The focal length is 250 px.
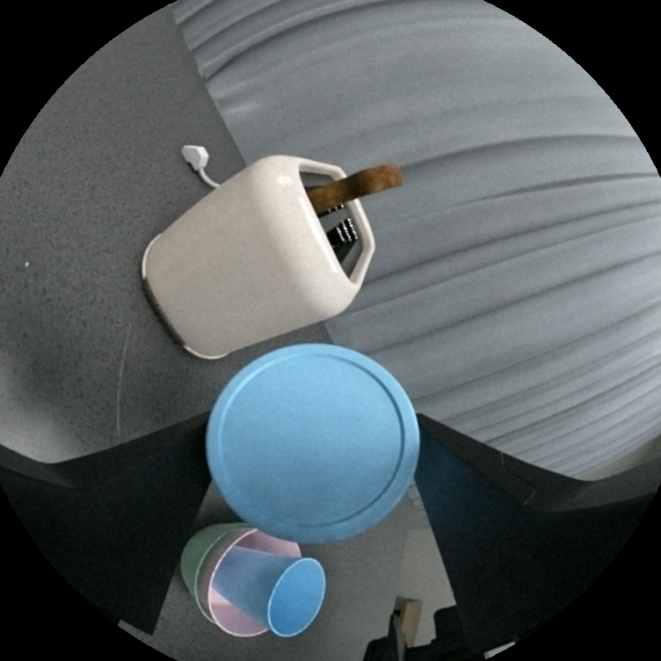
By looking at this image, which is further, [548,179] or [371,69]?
[548,179]

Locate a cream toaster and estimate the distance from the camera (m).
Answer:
(254,244), 0.136 m

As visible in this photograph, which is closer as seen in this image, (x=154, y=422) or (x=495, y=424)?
(x=154, y=422)

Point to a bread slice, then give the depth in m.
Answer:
(372, 183), 0.144 m

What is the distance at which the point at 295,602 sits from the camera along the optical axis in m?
0.123

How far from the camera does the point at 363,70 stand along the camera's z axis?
0.254 meters

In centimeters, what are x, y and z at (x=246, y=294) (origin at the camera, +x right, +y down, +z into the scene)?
(-5.4, -2.3, 15.5)

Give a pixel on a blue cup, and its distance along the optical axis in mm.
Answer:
(315, 425), 59 mm

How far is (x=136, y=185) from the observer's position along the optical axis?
170mm

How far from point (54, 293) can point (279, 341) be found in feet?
0.923

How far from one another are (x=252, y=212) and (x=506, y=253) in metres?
0.457

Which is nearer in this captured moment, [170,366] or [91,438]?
[91,438]

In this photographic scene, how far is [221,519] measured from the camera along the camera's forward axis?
178mm

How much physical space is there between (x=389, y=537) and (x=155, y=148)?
95.7 cm

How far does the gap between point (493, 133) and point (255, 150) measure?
0.418m

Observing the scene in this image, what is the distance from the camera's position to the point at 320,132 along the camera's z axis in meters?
0.322

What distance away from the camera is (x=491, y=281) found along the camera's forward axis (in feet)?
1.339

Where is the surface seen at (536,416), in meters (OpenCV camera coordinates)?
(0.621, 0.258, 0.545)

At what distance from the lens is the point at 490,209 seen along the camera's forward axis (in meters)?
0.346

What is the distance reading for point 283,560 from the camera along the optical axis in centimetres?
12.8
